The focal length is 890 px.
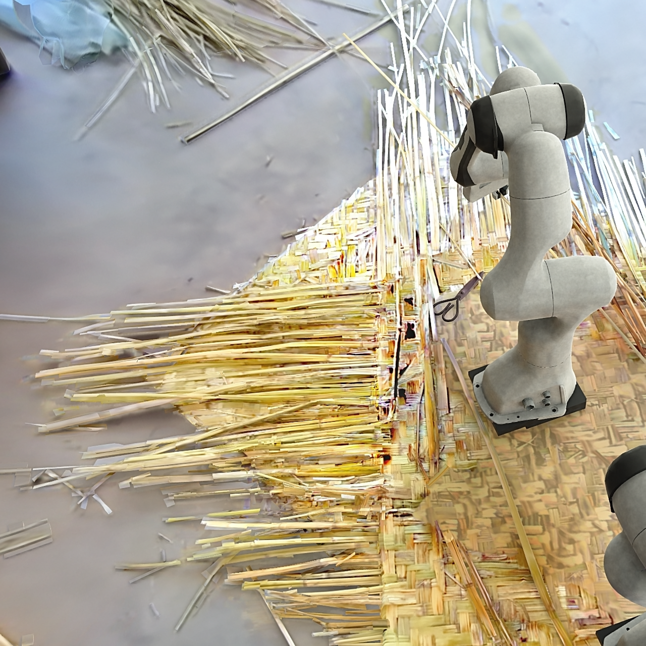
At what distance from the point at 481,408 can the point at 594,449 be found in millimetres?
256

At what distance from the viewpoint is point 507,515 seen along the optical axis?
1.872 metres

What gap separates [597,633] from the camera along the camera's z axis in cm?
164.3

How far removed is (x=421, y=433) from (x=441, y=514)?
206mm

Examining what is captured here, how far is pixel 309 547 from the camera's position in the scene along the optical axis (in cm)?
188.7

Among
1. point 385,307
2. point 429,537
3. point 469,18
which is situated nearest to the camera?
point 429,537

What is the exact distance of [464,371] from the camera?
2100 millimetres

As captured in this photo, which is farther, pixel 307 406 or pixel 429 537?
pixel 307 406

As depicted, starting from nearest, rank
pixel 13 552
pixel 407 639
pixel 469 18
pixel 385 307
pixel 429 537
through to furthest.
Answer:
1. pixel 407 639
2. pixel 429 537
3. pixel 13 552
4. pixel 385 307
5. pixel 469 18

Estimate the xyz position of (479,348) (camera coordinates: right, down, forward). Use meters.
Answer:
(0.373, 0.061, 2.131)

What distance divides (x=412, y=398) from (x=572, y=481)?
0.404 m

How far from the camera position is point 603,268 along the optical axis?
1669 millimetres

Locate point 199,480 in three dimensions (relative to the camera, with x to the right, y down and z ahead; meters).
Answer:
(-0.282, 0.358, 2.035)

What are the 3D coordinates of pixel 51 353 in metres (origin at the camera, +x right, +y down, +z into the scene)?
(-0.709, 0.080, 2.337)

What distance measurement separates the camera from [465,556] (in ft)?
5.977

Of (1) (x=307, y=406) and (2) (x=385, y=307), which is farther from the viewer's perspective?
(2) (x=385, y=307)

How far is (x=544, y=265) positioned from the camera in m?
1.688

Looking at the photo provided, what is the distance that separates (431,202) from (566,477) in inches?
34.41

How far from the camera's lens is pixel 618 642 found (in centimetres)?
159.3

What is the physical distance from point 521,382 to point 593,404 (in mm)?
220

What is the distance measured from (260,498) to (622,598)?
783 mm

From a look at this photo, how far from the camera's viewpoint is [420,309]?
2.232m

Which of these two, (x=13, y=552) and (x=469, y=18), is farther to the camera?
(x=469, y=18)
